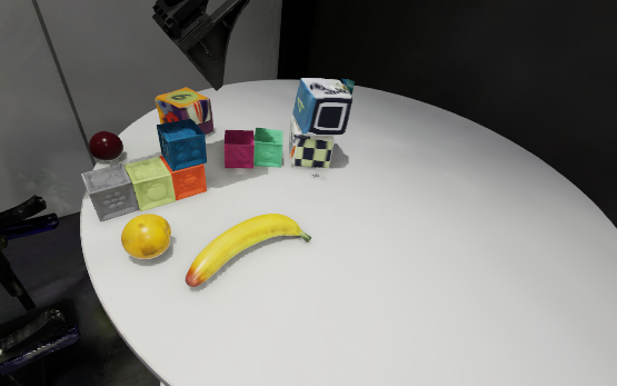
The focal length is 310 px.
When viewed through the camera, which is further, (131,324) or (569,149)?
(569,149)

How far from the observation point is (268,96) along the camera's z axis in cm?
87.2

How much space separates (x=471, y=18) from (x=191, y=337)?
1.161 meters

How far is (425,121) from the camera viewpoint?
2.886 ft

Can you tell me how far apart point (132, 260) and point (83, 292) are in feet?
3.132

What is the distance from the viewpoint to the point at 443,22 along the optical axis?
3.485 feet

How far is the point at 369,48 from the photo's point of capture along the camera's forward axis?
52.51 inches

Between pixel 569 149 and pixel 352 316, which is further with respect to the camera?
pixel 569 149

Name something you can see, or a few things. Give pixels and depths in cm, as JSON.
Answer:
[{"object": "grey cube", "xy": [103, 184], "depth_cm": 41.8}, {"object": "blue block", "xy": [187, 154], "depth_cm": 45.8}, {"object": "pink block", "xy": [241, 154], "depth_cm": 56.3}, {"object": "lime green block", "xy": [149, 187], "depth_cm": 44.5}, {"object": "yellow banana", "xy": [255, 235], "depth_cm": 41.7}]

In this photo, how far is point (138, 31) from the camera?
1.126m

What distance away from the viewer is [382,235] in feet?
1.624

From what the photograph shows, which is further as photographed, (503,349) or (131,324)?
(503,349)

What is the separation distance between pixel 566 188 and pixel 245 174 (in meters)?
0.695

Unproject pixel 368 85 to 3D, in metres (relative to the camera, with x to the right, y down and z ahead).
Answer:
(0.268, -0.486, 1.395)

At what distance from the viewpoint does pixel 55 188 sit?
1245mm

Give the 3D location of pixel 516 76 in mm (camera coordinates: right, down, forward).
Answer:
(615, -346, 938)

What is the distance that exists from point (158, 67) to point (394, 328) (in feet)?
4.319

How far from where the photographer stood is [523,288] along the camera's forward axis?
1.480 ft
